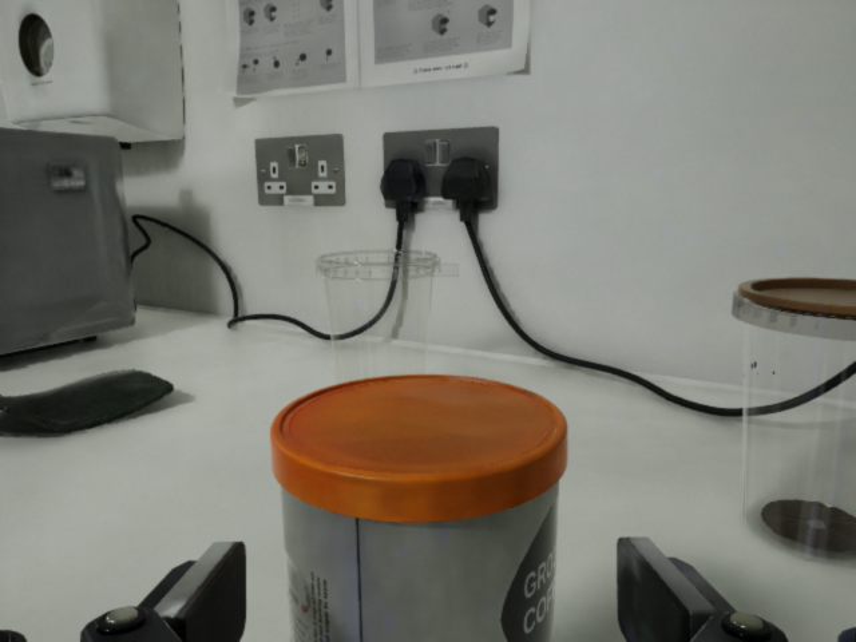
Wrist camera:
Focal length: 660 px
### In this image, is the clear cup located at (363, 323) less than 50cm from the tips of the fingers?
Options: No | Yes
Yes

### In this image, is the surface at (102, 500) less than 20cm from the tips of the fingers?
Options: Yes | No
No

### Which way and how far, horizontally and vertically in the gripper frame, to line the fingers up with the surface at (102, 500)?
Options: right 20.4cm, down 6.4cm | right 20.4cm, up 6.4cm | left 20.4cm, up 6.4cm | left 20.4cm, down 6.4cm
left 20.4cm, down 6.4cm

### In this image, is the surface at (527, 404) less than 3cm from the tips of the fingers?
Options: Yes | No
No

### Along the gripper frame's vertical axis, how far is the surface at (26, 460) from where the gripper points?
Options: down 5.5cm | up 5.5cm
down 5.5cm

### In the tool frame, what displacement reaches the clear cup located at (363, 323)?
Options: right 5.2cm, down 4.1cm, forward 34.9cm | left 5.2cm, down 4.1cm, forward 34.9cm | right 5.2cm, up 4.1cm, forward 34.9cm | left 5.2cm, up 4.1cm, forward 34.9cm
left 5.2cm, up 4.1cm, forward 34.9cm

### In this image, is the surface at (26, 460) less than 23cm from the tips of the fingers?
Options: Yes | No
No

